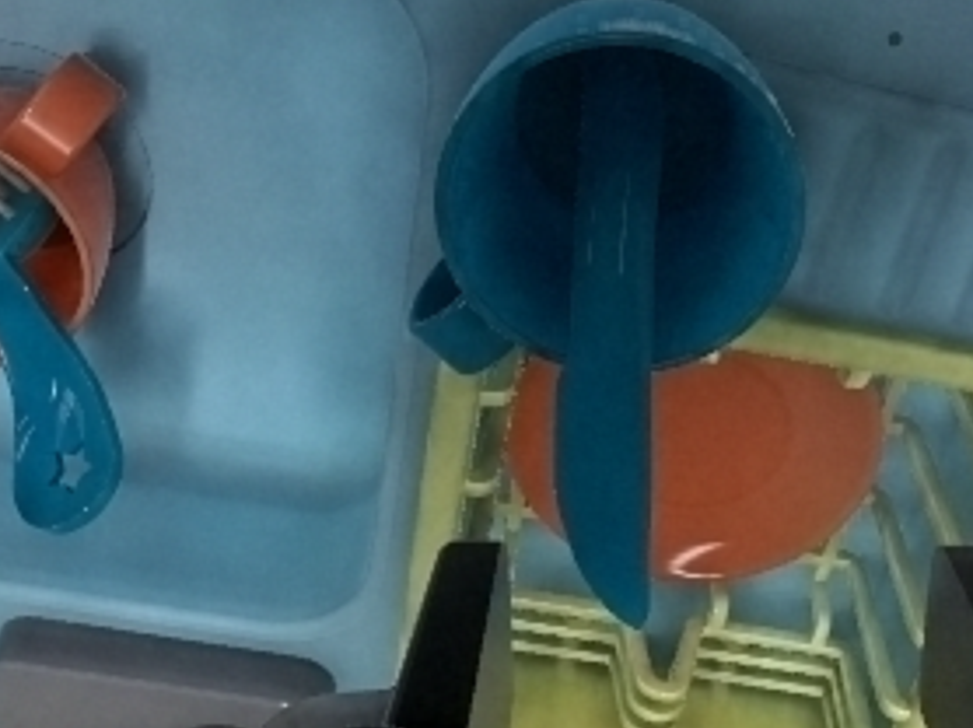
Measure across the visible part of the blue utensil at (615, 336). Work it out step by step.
Real span ≈ 1.4 cm
Opposite edges: (570, 335), (653, 338)
Span in pixels = √((653 − 570)² + (338 − 335)²) = 83 px
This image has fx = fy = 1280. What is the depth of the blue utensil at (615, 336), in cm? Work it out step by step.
Distance = focal length × real span / span in pixels = 1280 × 1.4 / 83 = 21.6 cm
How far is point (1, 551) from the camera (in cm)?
32.0
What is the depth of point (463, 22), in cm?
22.8
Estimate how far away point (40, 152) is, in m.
0.27
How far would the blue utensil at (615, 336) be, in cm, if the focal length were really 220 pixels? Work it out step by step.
Distance = focal length × real span / span in pixels = 220 × 1.4 / 83 = 3.7 cm
